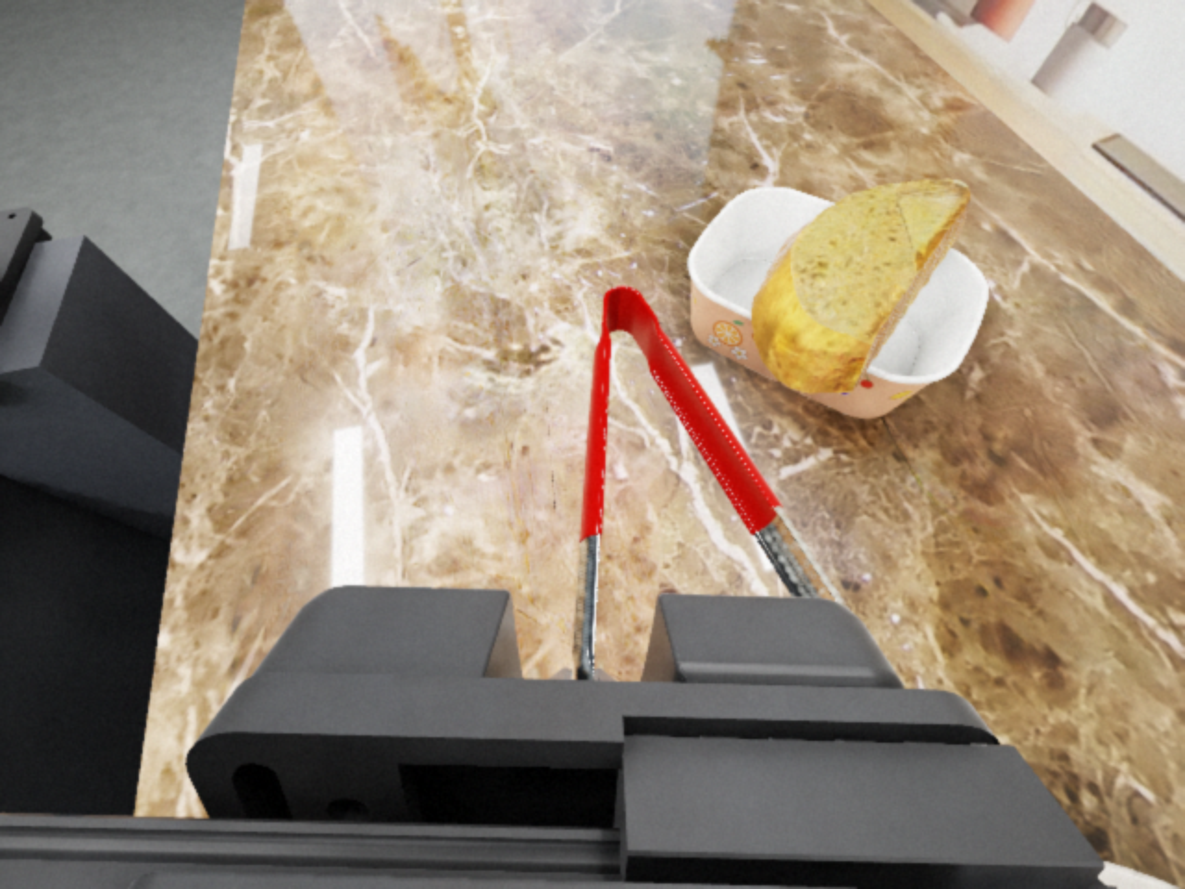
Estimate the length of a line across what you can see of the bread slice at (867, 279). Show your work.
True span ≈ 7.6 cm
Endpoints: (796, 230), (908, 307)
Span in the image = √((908 - 796)² + (307 - 230)²) = 136 px
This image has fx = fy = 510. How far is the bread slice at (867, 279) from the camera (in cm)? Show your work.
Distance from the camera = focal length · true span / span in the image = 510 · 7.6 / 136 = 28.5 cm
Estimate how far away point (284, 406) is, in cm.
33.6
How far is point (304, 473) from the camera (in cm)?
31.3
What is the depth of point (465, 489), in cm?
30.5
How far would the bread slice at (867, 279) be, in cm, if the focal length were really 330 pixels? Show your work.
Distance from the camera = focal length · true span / span in the image = 330 · 7.6 / 136 = 18.4 cm
